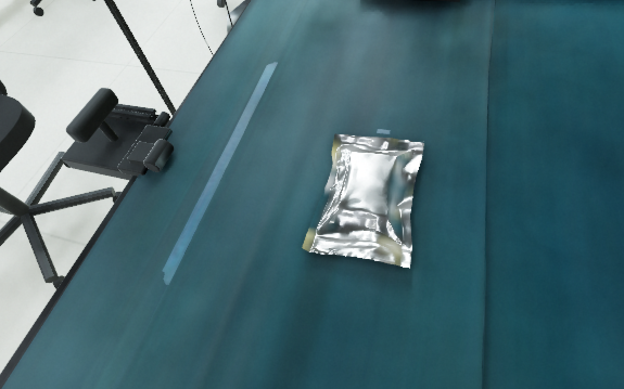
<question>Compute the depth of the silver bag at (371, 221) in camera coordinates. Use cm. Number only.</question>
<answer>40.6</answer>
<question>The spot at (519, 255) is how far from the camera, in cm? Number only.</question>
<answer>38.2</answer>
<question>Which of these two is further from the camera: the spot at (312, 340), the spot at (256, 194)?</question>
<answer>spot at (256, 194)</answer>
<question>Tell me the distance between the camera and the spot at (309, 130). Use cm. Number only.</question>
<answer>51.1</answer>
